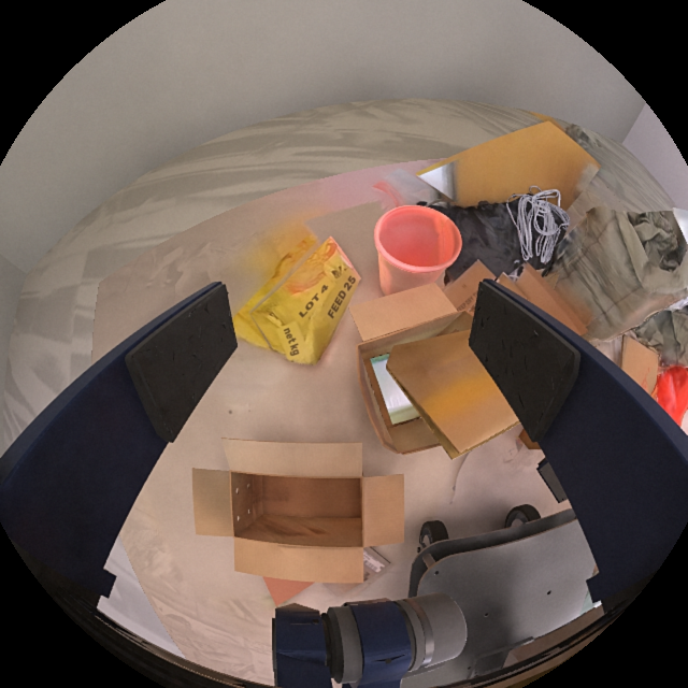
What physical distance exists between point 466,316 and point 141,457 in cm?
70.4

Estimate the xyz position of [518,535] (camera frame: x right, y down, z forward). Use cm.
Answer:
(42.0, 46.2, 42.6)

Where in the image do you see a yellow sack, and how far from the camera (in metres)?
[309,313], 0.898 metres

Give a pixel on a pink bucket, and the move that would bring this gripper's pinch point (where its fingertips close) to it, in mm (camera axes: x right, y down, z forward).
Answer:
[404, 251], offset (221, -332, 837)

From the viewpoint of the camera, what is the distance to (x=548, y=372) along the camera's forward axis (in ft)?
0.153

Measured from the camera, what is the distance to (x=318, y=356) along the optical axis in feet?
2.824

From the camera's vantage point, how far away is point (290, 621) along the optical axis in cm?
9.3

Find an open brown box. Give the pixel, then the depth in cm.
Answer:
(298, 515), 71.1 cm

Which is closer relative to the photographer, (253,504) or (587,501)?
(587,501)

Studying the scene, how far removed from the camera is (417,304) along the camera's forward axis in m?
0.652

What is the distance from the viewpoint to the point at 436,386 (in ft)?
1.409

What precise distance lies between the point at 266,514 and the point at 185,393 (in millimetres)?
863

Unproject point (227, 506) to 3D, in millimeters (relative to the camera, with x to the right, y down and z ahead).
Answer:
(-282, 393, 519)

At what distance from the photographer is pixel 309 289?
0.927m

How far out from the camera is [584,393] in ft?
0.121

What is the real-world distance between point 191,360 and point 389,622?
0.179m

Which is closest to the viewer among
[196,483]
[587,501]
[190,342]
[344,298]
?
[587,501]

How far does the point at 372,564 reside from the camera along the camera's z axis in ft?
2.100

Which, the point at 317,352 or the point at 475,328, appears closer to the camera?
the point at 475,328

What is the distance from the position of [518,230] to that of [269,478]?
128.4 cm
